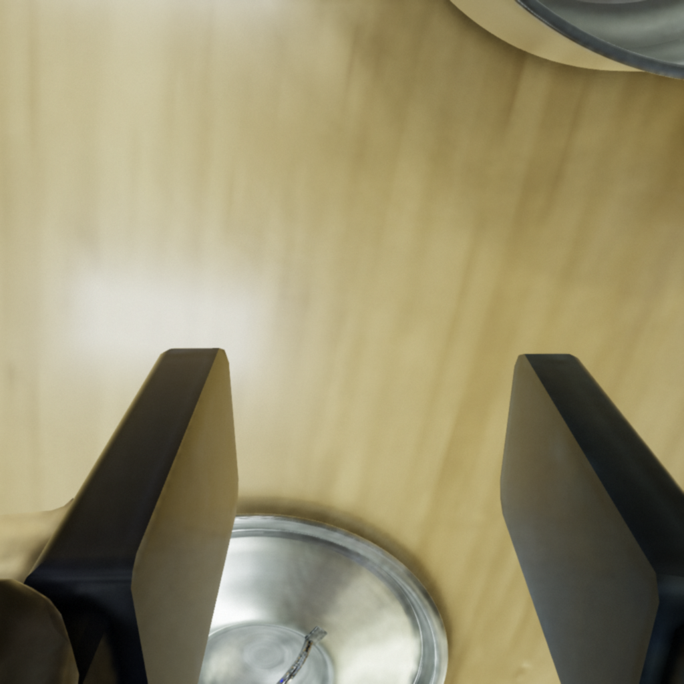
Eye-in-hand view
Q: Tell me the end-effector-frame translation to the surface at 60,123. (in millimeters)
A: Left by 69 millimetres, up by 26 millimetres, forward by 89 millimetres
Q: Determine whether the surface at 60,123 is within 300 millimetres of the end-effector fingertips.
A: Yes
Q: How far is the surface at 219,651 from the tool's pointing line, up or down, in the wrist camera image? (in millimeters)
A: Down by 137 millimetres
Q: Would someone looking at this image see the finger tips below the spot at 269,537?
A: No
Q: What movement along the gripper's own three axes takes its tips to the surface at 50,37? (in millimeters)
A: Left by 68 millimetres, up by 44 millimetres, forward by 89 millimetres
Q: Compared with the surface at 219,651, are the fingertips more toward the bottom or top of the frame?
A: Top
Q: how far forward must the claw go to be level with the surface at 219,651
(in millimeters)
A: 83 millimetres
